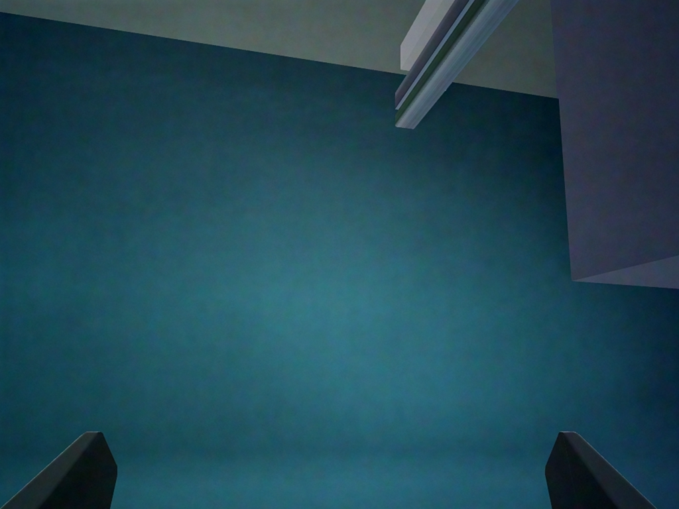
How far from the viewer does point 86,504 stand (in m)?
0.094

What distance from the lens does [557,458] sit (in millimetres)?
101

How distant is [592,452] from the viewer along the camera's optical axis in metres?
0.093

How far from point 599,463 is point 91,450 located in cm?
9.2

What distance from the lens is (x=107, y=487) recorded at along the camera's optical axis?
10.3 centimetres

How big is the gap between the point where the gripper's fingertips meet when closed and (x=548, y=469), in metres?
0.045

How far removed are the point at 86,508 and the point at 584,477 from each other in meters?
0.090

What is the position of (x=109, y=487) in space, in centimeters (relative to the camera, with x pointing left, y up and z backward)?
(4.6, -4.7, -10.4)

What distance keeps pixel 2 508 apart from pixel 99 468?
0.021 meters

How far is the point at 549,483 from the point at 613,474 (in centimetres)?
2.1

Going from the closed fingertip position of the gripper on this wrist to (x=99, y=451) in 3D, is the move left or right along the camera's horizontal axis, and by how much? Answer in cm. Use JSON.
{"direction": "left", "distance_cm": 4.5}

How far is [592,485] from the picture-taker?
8.7 cm

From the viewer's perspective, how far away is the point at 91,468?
0.315 ft

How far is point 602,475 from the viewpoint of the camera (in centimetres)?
8.7

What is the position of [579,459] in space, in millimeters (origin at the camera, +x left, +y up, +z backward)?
(-43, -37, -92)

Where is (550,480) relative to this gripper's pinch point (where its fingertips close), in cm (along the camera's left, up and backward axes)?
(-4.5, -0.6, 0.0)

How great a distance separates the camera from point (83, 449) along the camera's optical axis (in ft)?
0.308

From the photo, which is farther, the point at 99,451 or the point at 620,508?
the point at 99,451

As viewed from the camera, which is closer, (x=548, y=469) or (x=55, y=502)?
(x=55, y=502)

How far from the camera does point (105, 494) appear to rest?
0.102 m

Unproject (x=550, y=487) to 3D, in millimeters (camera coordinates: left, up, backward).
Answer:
(-43, -47, -104)

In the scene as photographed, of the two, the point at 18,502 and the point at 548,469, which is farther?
the point at 548,469
